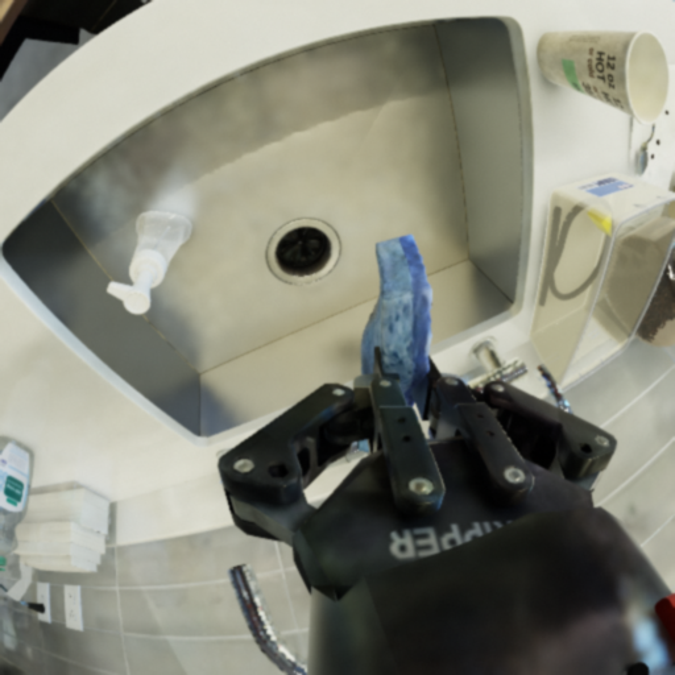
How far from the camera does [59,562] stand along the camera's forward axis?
36.1cm

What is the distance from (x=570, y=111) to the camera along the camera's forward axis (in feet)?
0.78

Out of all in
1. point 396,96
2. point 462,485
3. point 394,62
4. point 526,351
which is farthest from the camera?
point 526,351

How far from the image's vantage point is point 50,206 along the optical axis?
29.5 centimetres

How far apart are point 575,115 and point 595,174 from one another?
0.10 metres

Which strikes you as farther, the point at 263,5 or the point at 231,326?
the point at 231,326

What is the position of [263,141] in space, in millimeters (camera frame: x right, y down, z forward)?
(-93, -245, 354)

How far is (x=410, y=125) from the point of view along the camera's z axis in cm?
38.1

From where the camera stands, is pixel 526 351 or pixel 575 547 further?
pixel 526 351

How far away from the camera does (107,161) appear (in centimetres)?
30.0

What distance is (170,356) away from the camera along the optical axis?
512 mm

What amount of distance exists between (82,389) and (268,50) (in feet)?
1.37

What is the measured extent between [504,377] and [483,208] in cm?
25.4

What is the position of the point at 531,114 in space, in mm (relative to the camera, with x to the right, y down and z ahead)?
(199, -228, 240)

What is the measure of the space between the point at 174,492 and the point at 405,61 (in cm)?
80.5

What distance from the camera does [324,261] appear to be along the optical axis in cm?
52.3

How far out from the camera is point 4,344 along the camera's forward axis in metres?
0.25

